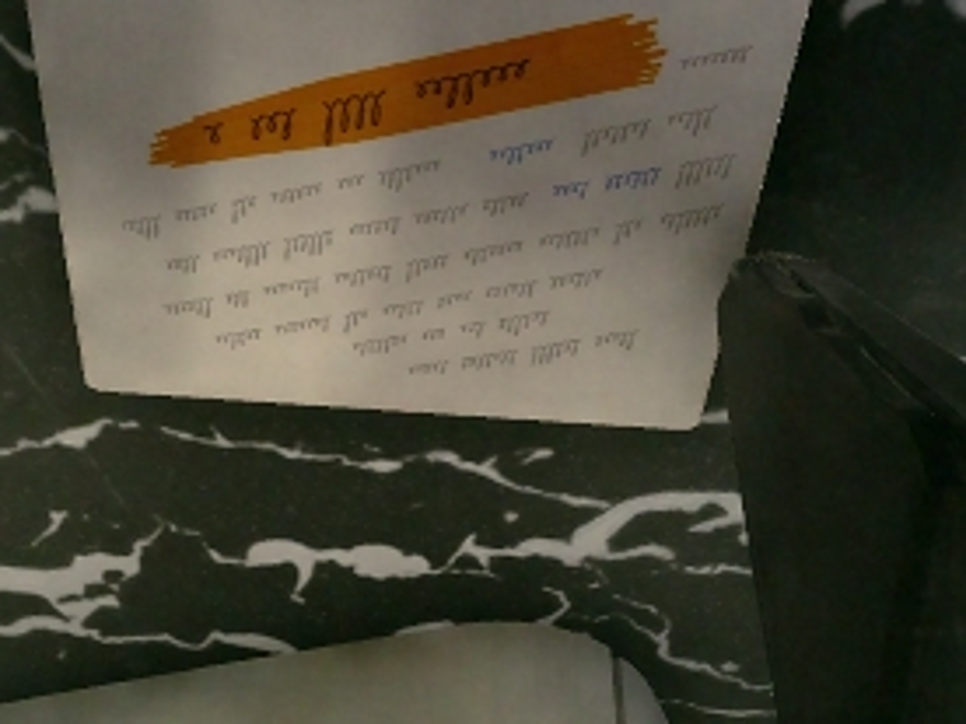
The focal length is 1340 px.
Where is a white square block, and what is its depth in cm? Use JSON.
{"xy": [509, 113], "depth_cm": 14.0}
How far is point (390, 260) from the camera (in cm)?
15.3
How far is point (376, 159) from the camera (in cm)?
14.5
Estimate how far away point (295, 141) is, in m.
0.144
